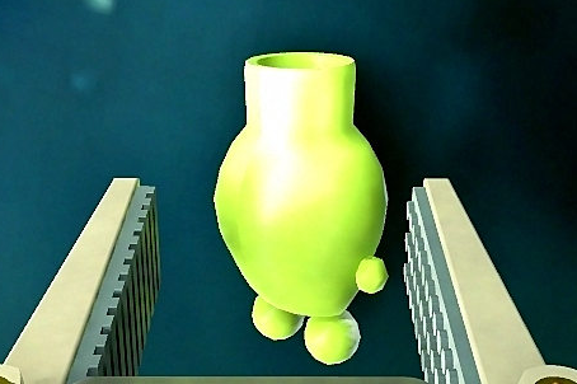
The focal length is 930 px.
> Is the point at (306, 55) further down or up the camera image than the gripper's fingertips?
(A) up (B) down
A
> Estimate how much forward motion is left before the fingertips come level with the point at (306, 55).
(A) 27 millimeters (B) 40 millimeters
A
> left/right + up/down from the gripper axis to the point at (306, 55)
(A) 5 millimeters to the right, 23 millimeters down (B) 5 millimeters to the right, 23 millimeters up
B
